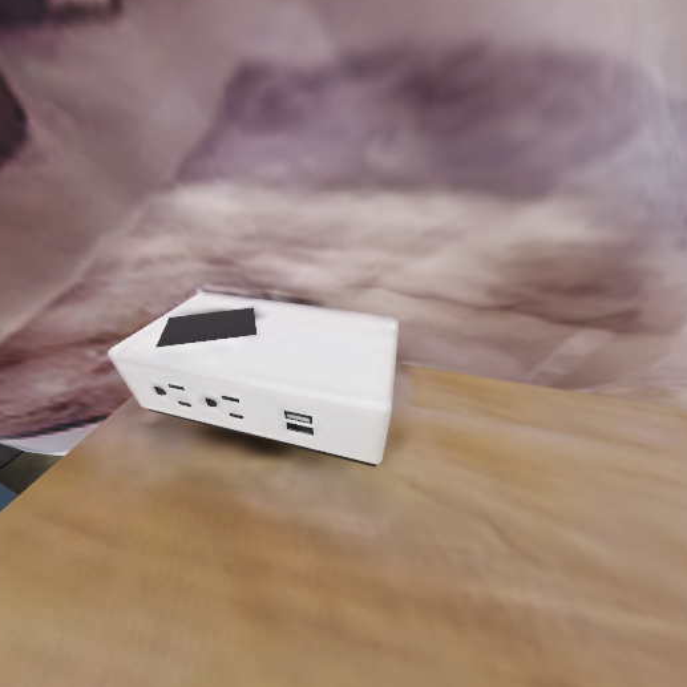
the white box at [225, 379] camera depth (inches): 4
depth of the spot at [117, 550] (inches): 4
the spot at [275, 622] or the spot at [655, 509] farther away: spot at [655, 509]
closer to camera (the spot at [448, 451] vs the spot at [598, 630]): spot at [598, 630]
